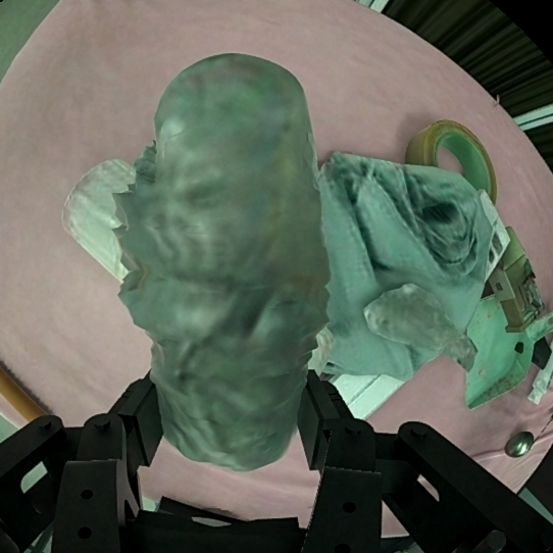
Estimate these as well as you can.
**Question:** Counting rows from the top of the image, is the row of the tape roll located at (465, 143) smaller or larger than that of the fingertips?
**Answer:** smaller

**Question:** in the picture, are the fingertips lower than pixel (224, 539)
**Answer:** no

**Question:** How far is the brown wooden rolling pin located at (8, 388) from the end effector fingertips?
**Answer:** about 0.326 metres

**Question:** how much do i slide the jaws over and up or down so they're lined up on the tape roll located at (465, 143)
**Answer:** right by 0.225 metres, up by 0.180 metres

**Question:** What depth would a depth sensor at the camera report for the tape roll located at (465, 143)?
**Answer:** about 0.169 metres

